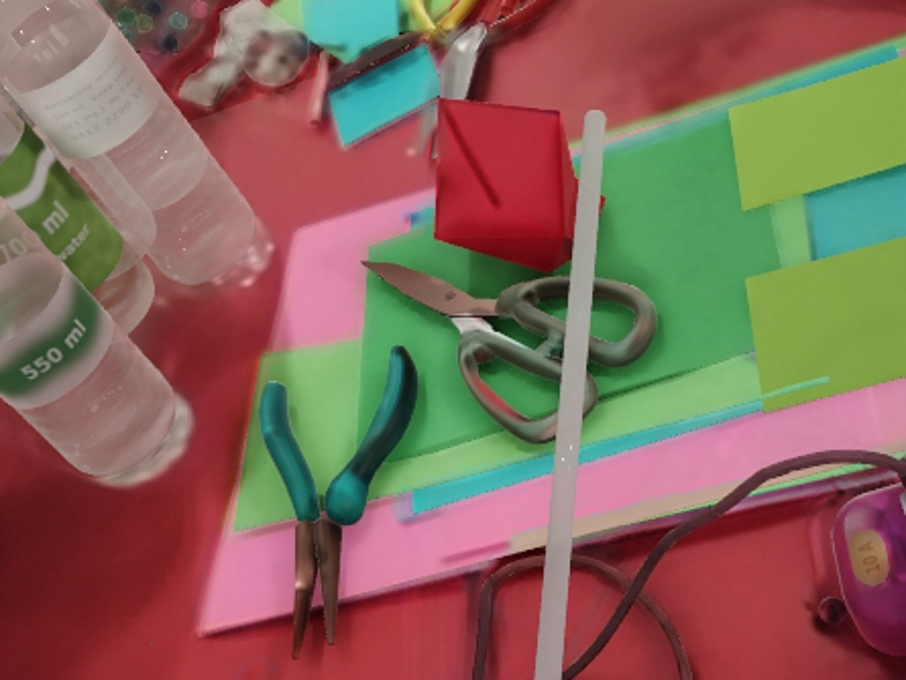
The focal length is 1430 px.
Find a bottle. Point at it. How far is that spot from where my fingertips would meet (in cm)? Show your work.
Where the fingertips would meet: pixel (455, 355), depth ≈ 7.9 cm
Bottle: pixel (90, 110), depth ≈ 72.3 cm
Ahead = object depth - fingertip depth = 72.3 - 7.9 = 64.4 cm
Right of the fingertips ≈ -21.6 cm
Down from the fingertips ≈ -7.2 cm
Straight-line distance = sqrt(ahead^2 + right^2 + down^2) = sqrt(64.4^2 + (-21.6)^2 + (-7.2)^2) = 68.3 cm
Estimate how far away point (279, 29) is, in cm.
96.5
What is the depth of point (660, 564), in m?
0.552
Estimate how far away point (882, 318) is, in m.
0.586
